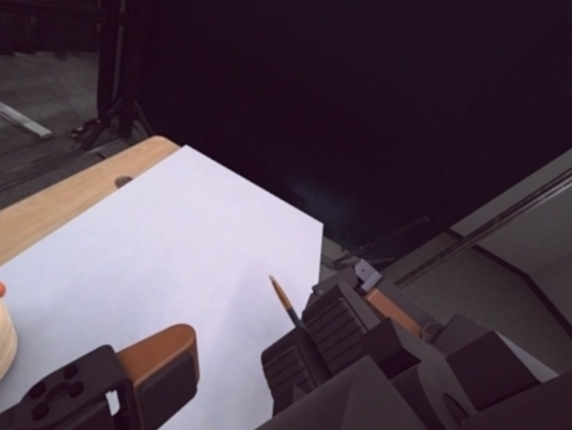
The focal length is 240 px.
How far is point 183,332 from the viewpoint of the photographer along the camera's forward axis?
99mm

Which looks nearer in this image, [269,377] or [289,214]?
[269,377]

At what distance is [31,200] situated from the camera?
37.0 centimetres

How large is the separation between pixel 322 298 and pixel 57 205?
534 mm

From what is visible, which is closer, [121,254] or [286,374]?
[286,374]

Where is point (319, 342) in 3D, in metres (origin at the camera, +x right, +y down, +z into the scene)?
(0.011, 0.051, 0.102)

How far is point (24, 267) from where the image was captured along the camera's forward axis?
295mm

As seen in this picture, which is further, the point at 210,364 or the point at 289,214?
the point at 289,214

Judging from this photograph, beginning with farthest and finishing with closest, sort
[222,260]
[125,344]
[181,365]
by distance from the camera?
[222,260] → [125,344] → [181,365]

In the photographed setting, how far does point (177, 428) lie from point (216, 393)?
0.06 m

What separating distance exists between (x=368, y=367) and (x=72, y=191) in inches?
23.73

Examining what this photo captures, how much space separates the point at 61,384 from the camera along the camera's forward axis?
0.225ft

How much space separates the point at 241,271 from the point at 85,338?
27.3cm

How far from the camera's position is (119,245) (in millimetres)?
391

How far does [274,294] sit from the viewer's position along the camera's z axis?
510mm

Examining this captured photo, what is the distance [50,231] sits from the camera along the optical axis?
35.7 centimetres

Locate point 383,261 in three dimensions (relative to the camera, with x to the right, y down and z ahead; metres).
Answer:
(0.623, 0.313, 1.769)

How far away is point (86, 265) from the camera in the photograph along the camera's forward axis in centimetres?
34.2

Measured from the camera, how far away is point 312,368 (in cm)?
10.3

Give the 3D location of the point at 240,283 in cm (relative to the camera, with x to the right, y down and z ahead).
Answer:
(-10.1, 13.8, 48.3)

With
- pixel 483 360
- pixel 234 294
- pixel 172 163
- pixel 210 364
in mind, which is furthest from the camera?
pixel 172 163

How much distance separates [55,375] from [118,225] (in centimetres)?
42.5

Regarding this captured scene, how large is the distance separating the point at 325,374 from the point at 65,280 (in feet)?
1.33
